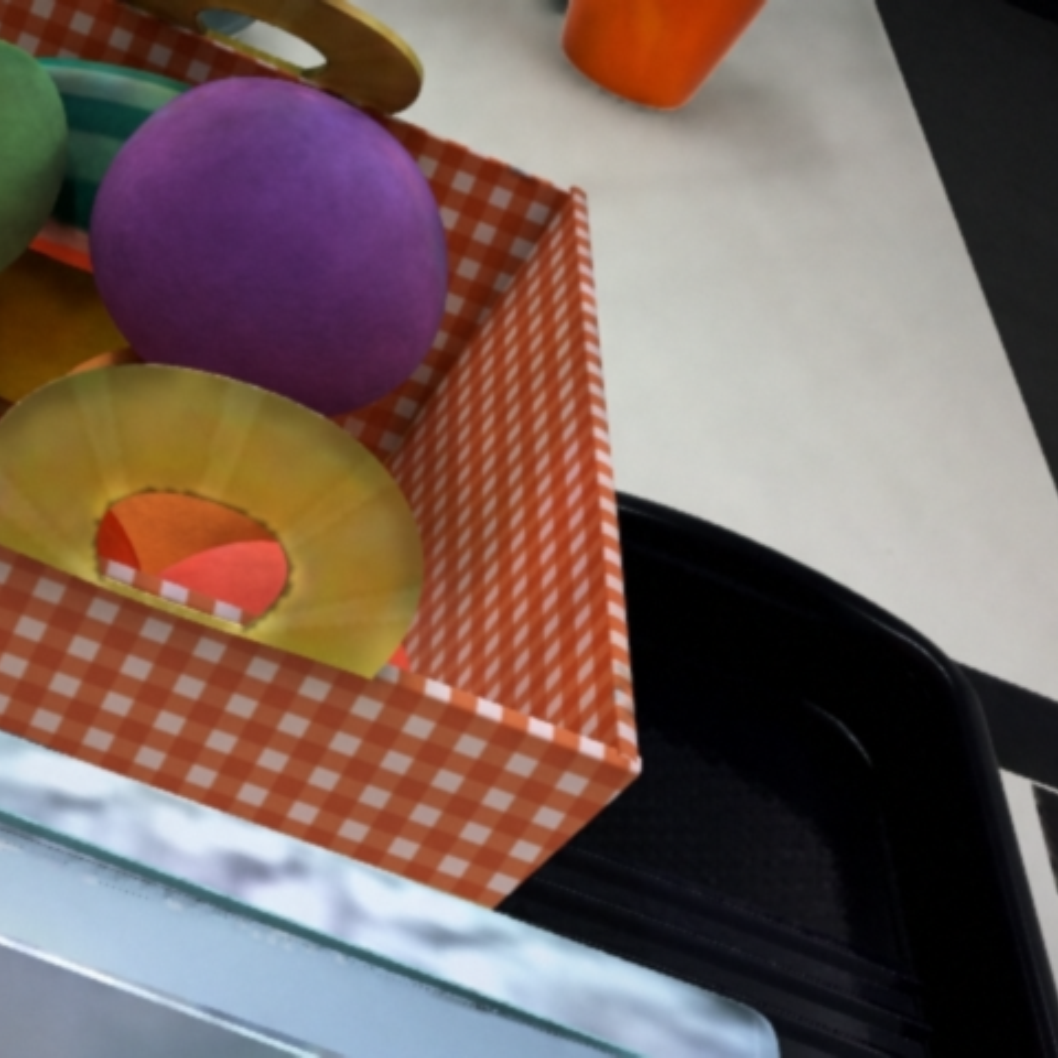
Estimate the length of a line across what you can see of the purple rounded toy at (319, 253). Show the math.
True size ≈ 7.9 cm
Edges: (101, 185), (446, 293)
Size in pixels = √((446 - 101)² + (293 - 185)²) = 362 px
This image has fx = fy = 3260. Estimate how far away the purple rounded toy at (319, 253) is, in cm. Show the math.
Distance = focal length · true size / size in pixels = 3260 · 7.9 / 362 = 71.1 cm
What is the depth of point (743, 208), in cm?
113.6
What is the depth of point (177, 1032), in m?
0.302
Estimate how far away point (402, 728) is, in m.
0.581
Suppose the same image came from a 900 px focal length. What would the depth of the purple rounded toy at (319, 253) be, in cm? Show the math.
Distance = focal length · true size / size in pixels = 900 · 7.9 / 362 = 19.6 cm
